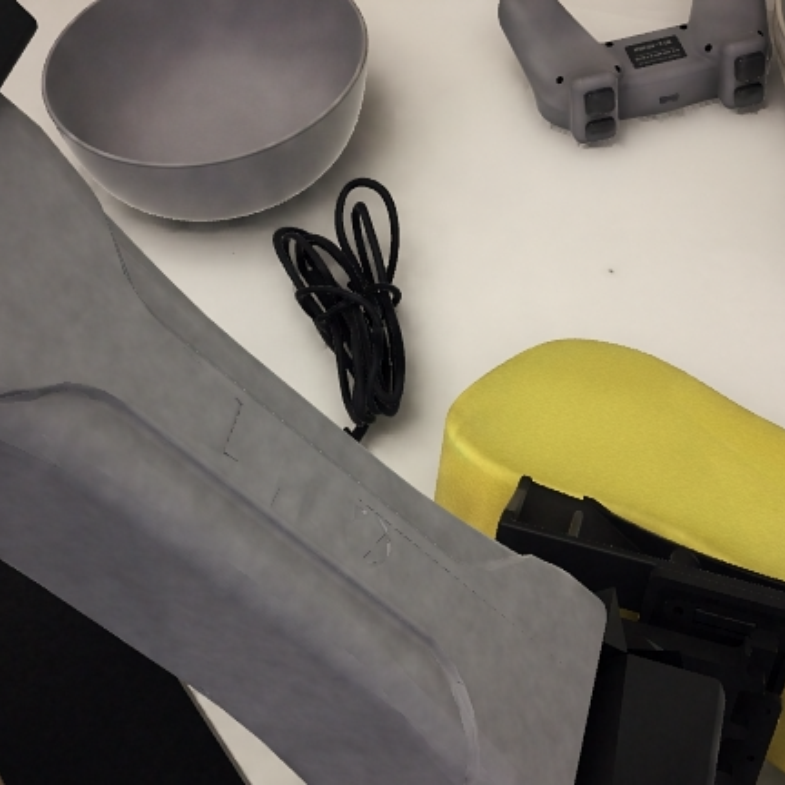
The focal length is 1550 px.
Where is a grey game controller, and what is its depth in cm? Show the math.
Position in the image: (656, 82)
Edges: (523, 71), (768, 71)
Apparent size = 768 - 523 = 245 px
Real size ≈ 12.8 cm
Distance from the camera = focal length * real size / apparent size = 1550 * 12.8 / 245 = 81.0 cm
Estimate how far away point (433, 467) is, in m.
0.699
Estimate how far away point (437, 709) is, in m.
0.312
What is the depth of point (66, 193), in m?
0.282
